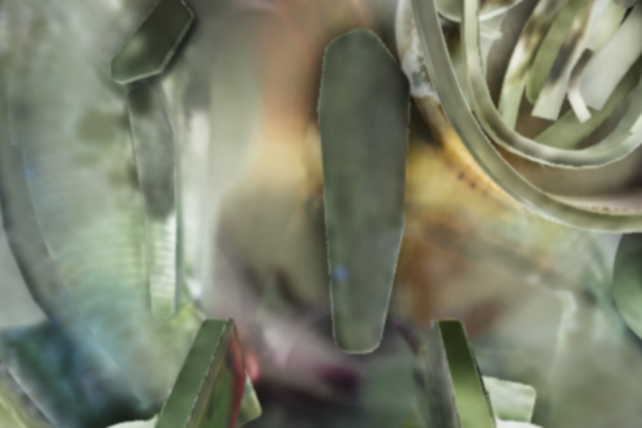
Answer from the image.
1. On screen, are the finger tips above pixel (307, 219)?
no
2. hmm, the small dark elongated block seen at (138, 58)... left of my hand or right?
left
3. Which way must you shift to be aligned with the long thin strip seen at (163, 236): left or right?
left
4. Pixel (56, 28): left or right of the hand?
left
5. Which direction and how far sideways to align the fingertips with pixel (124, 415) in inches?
2.9 inches left
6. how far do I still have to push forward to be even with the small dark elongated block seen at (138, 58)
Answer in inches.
roughly 2.6 inches
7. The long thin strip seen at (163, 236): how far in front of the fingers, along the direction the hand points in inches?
roughly 1.9 inches
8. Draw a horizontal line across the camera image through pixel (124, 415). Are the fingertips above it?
yes
